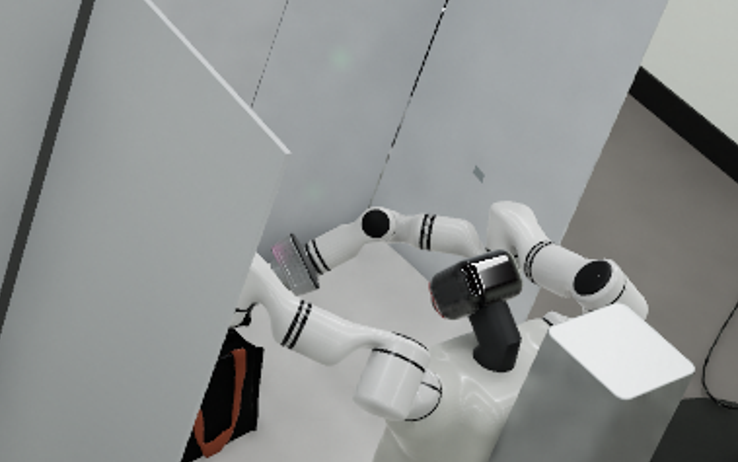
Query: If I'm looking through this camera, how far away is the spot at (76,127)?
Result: Approx. 9.9 feet
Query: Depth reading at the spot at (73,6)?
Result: Approx. 9.8 feet
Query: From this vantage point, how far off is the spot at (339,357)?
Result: Approx. 10.9 feet
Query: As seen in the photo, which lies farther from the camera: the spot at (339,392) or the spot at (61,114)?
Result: The spot at (339,392)
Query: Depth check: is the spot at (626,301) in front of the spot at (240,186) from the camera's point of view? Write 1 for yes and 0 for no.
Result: 0
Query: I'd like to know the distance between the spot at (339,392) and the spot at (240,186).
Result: Approx. 4.6 feet
